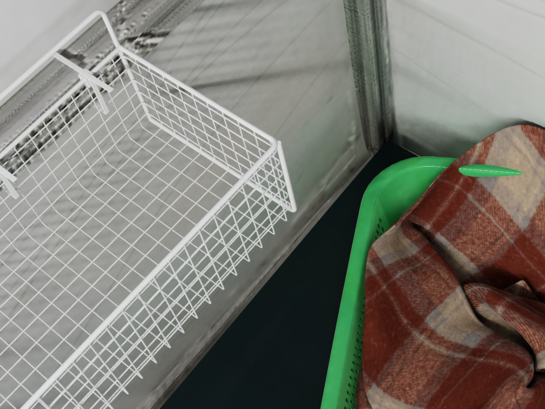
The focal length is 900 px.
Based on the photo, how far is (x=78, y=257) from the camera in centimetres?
75.5

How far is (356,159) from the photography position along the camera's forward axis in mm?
1058

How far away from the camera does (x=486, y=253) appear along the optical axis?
2.902ft

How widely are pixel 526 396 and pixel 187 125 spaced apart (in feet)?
1.185

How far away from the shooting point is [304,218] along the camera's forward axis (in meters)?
1.031

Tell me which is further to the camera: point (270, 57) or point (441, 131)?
point (441, 131)

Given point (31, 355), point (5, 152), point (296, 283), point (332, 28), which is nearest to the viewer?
point (5, 152)

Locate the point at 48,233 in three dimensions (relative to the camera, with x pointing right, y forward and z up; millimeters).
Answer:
(-176, 709, -23)

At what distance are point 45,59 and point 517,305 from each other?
18.54 inches

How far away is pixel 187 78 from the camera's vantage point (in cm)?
74.8

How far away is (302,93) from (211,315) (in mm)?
262

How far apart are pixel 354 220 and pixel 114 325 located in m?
0.287

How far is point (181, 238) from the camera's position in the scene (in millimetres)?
864

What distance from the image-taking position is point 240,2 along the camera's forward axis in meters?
0.749

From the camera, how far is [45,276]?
73.3 centimetres

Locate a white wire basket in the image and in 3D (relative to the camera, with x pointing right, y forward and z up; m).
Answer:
(84,75), at (-0.125, 0.599, 0.086)

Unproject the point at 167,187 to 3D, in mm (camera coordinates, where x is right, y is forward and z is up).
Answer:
(-93, 806, 15)

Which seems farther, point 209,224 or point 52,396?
point 209,224
